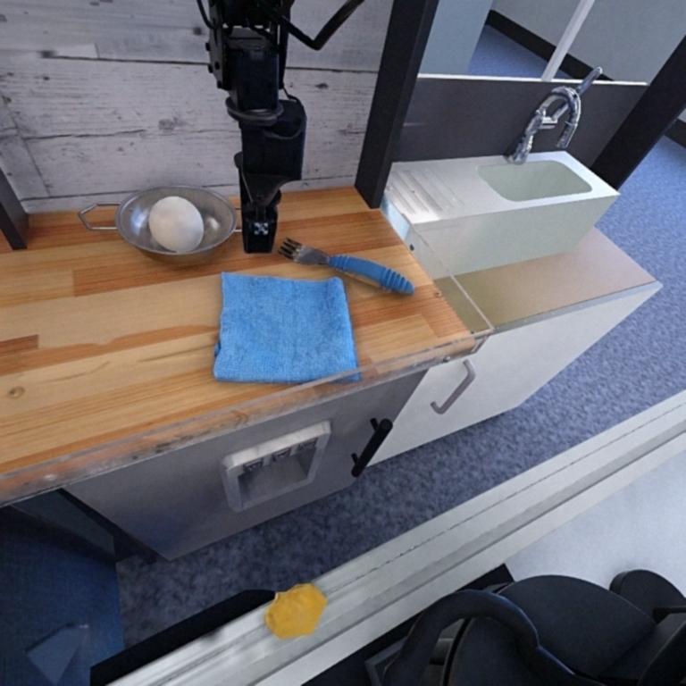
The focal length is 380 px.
the blue cloth seen at (x=270, y=335) camera depth	302 millimeters.
line length the blue cloth seen at (x=270, y=335) to the white ovoid seen at (x=171, y=213)	136 millimeters.
the fork seen at (x=347, y=265) z distance from camera	355 millimeters.
closer to viewer the point at (x=375, y=419) vs the white ovoid seen at (x=171, y=213)	The white ovoid seen at (x=171, y=213).
the point at (x=637, y=391) distance from the fork seen at (x=347, y=265)	1113 millimeters.
